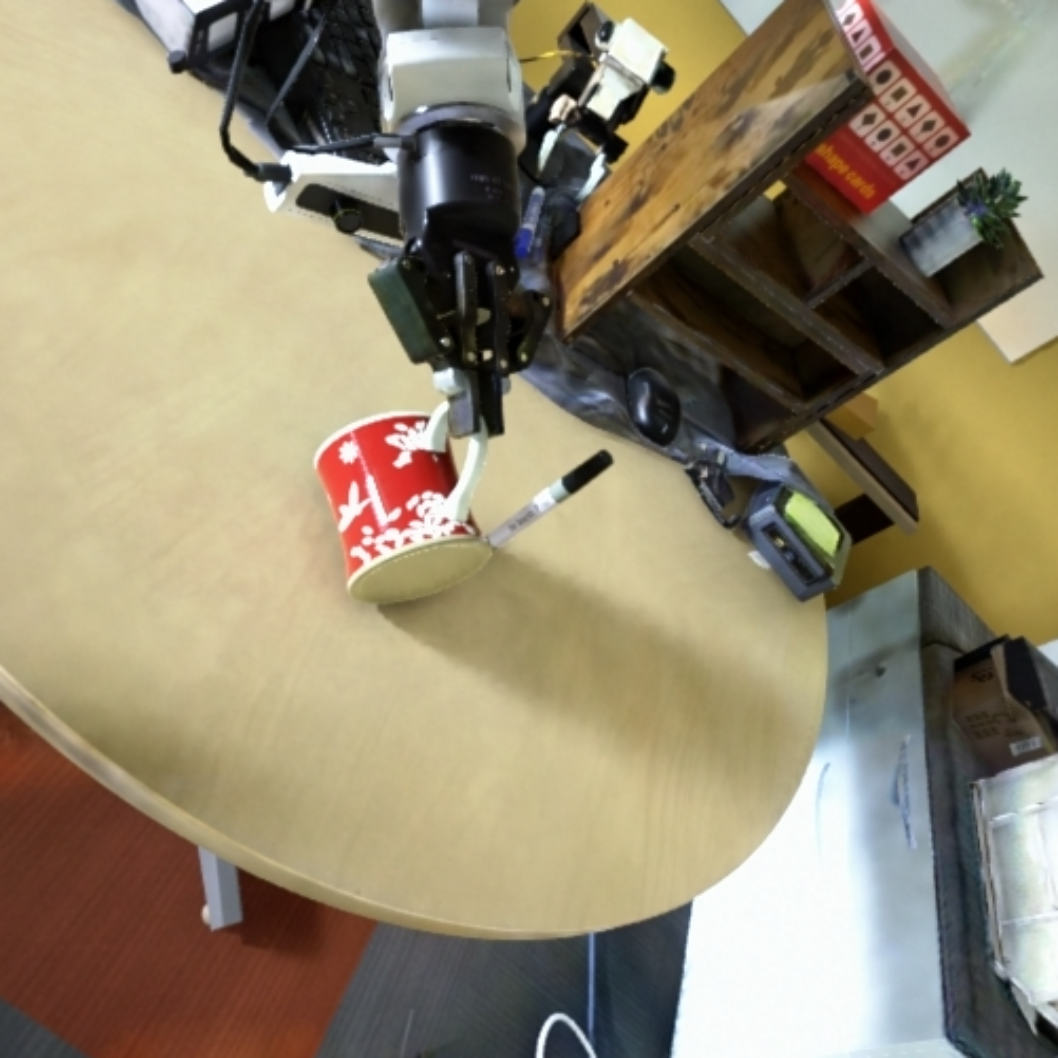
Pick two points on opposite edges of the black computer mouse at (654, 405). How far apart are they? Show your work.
Actual size: about 8.7 cm
Opposite edges: (637, 371), (673, 443)
Size in the image = sqrt((673 - 637)^2 + (443 - 371)^2) = 80 px
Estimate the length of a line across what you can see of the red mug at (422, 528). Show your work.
Actual size: about 12.6 cm
Opposite edges: (392, 414), (439, 591)
Size in the image = sqrt((439 - 392)^2 + (591 - 414)^2) = 183 px
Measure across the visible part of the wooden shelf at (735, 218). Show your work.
Actual size: about 36.0 cm
Opposite edges: (659, 124), (872, 386)
Size in the image = sqrt((872 - 659)^2 + (386 - 124)^2) = 338 px
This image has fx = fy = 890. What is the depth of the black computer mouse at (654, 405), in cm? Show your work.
Depth = focal length * actual size / size in the image = 890 * 8.7 / 80 = 96.8 cm
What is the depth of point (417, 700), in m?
0.580
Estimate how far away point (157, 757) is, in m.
0.455
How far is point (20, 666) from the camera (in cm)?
43.3
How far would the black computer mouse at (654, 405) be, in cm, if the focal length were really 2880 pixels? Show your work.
Depth = focal length * actual size / size in the image = 2880 * 8.7 / 80 = 313.2 cm
